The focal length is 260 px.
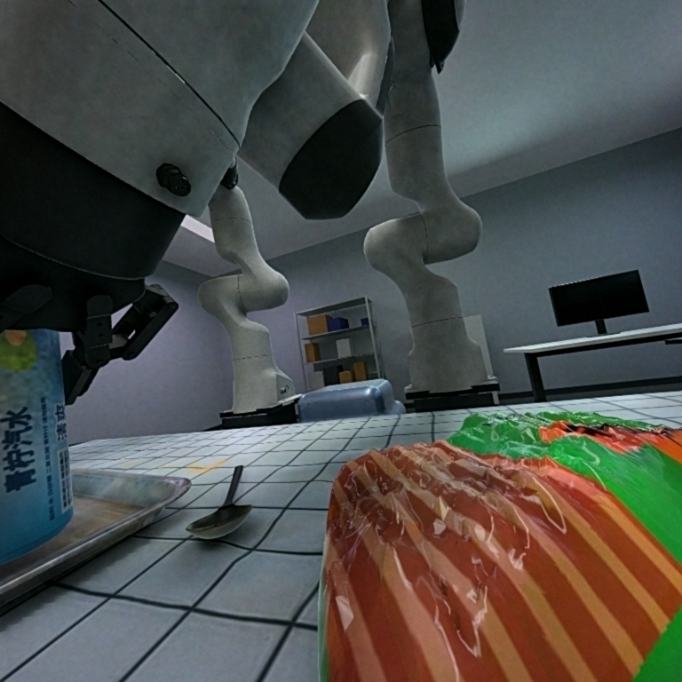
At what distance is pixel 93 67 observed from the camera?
0.09 meters

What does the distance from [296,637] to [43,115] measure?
0.20 m

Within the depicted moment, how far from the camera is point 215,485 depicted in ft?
0.77

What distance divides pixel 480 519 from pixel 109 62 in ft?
0.62

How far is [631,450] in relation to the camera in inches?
3.34

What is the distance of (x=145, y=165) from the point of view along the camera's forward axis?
0.11m

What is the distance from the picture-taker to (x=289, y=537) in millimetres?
144

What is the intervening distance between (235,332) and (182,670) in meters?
0.67

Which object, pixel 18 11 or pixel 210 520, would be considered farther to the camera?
pixel 210 520

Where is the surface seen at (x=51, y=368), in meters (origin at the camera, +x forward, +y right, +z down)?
(0.168, -0.188, 0.018)

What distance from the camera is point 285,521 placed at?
0.16 meters

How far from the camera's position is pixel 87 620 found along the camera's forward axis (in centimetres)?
10.8

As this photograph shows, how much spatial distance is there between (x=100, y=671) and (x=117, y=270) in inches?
6.19

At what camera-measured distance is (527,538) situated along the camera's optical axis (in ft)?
0.21

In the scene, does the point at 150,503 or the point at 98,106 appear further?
the point at 150,503

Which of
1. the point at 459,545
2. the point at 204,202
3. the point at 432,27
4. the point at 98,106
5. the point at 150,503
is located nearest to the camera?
the point at 459,545

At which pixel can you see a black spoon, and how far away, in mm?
(226,514), 170 mm

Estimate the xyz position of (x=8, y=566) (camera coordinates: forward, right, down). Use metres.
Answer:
(0.154, -0.199, 0.135)
